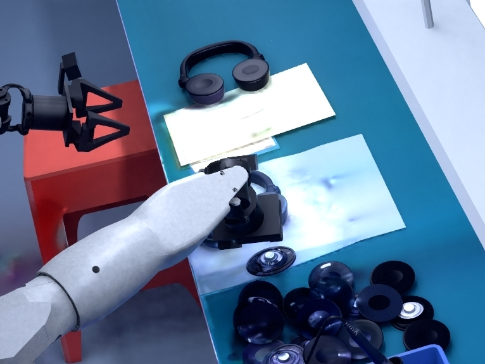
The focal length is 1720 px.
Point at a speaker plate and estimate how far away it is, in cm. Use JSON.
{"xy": [386, 309], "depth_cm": 254.8}
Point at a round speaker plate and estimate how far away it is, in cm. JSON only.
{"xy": [282, 256], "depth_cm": 270.6}
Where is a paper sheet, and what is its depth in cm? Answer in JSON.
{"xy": [207, 131], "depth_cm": 304.0}
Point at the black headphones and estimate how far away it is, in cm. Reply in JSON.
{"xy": [209, 90], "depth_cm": 310.7}
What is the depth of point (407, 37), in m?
1.52
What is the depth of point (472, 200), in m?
1.31
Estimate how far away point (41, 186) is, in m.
3.46
